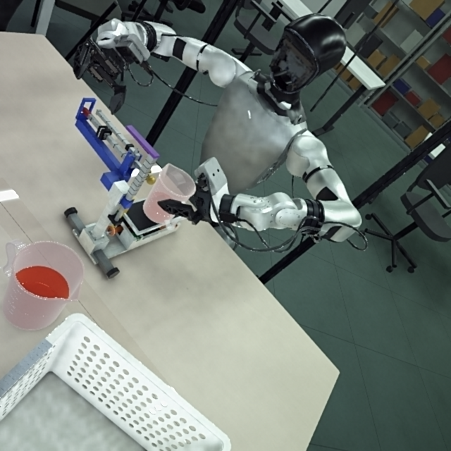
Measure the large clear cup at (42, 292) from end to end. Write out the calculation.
Real size ≈ 13.8 cm
Endpoints: (40, 329), (45, 241)
Size in pixels = √((45 − 40)² + (329 − 241)²) = 88 px
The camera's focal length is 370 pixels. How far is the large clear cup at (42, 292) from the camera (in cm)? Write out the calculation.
Distance = focal length × real size ÷ size in pixels = 370 × 13.8 ÷ 88 = 58.0 cm
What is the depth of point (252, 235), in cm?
232.9
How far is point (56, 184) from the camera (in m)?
0.751
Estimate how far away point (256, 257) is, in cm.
221.6
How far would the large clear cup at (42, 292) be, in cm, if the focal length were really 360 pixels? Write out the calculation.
Distance = focal length × real size ÷ size in pixels = 360 × 13.8 ÷ 88 = 56.5 cm
